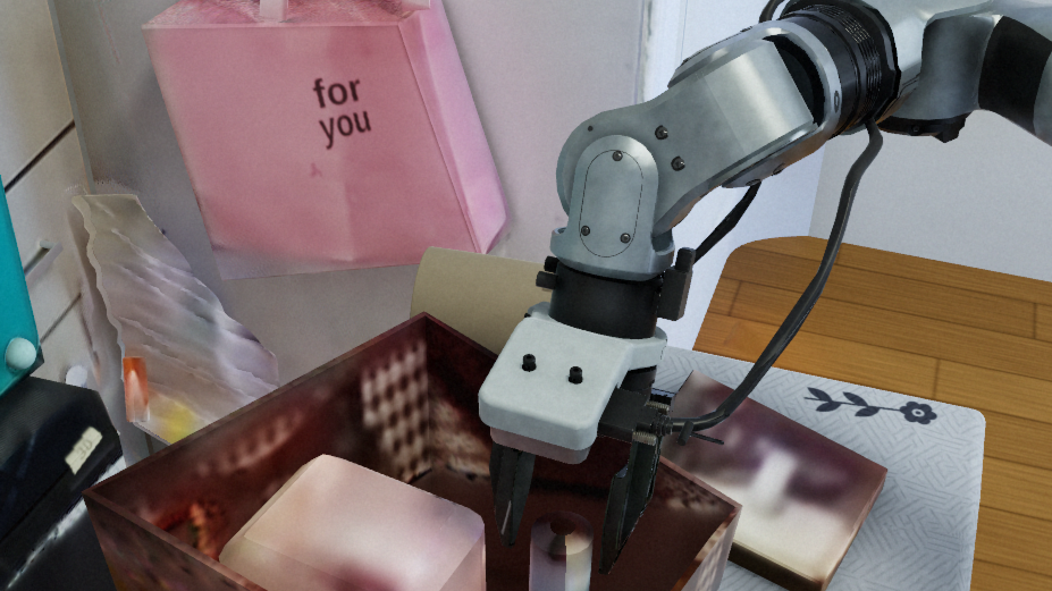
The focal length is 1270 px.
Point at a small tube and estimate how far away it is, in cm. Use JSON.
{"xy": [569, 573], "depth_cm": 60.2}
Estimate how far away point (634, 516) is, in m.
0.585
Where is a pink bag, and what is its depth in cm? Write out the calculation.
Pixel: (348, 99)
Endpoints: (172, 125), (453, 38)
Size in the image = sqrt((453 - 172)^2 + (125 - 38)^2) = 294 px
Real size ≈ 31.6 cm
Distance = focal length * real size / size in the image = 1270 * 31.6 / 294 = 136.5 cm
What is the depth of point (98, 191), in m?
1.565
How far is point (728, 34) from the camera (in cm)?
176.6
